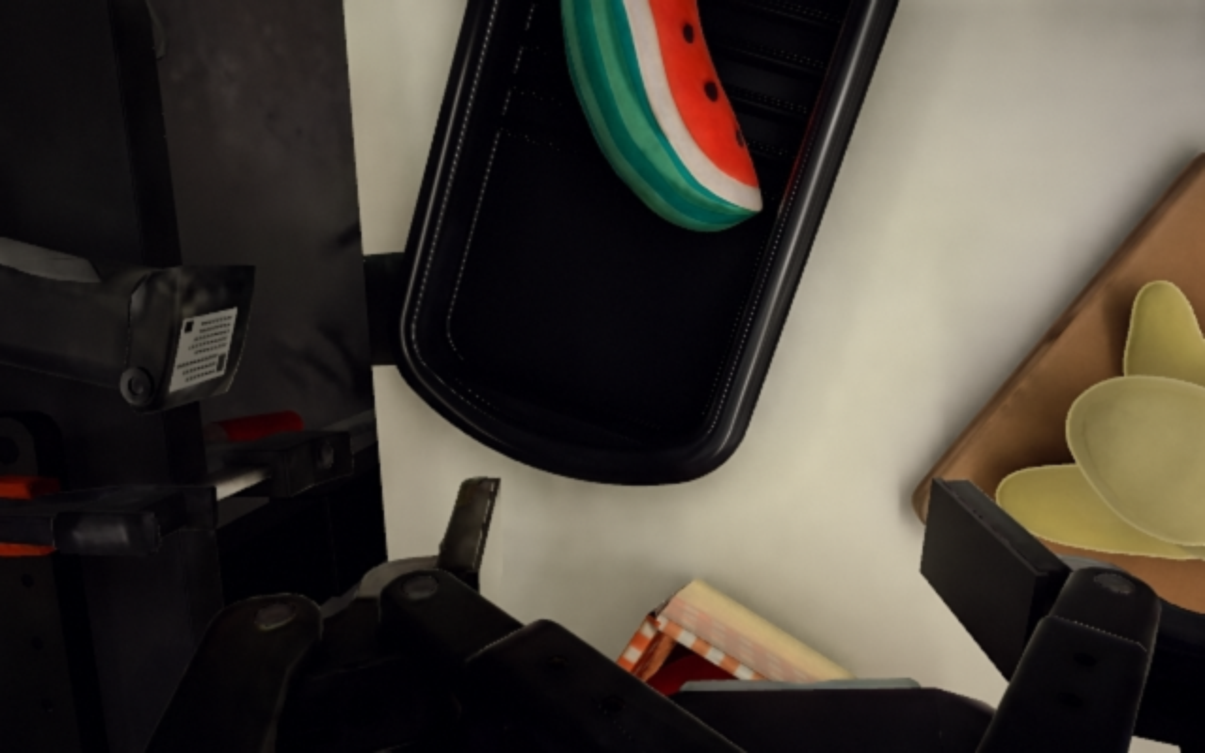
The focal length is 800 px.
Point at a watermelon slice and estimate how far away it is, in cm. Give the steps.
Location: (650, 138)
Opposite edges: (593, 132), (722, 87)
Size in the image = sqrt((722 - 593)^2 + (132 - 87)^2) = 137 px
Real size ≈ 5.1 cm
Distance from the camera = focal length * real size / size in the image = 800 * 5.1 / 137 = 29.8 cm
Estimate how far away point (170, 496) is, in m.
0.27
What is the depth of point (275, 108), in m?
1.17
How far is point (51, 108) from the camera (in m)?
0.29
